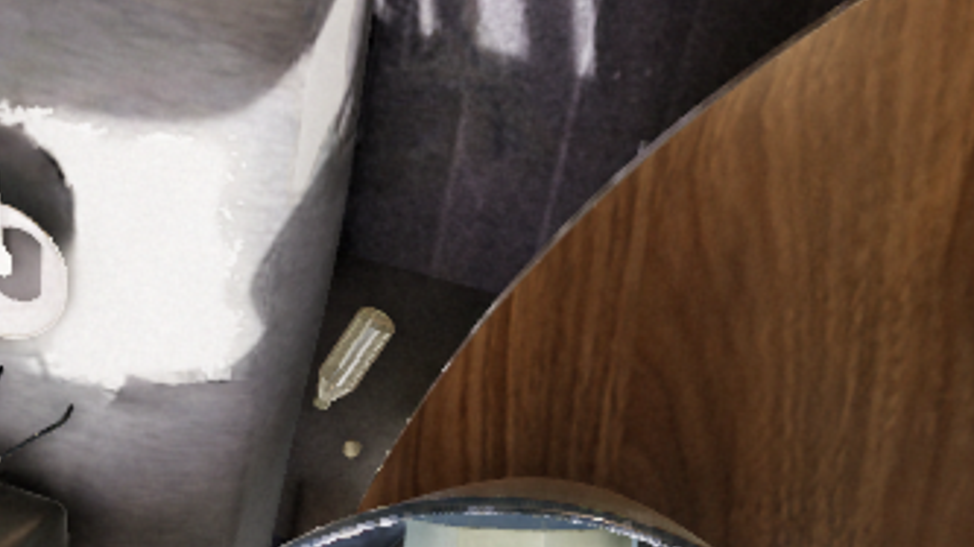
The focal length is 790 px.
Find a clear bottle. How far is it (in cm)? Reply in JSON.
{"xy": [370, 332], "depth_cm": 129.7}
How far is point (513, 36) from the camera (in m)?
1.19
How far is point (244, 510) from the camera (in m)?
1.13
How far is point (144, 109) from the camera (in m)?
0.86
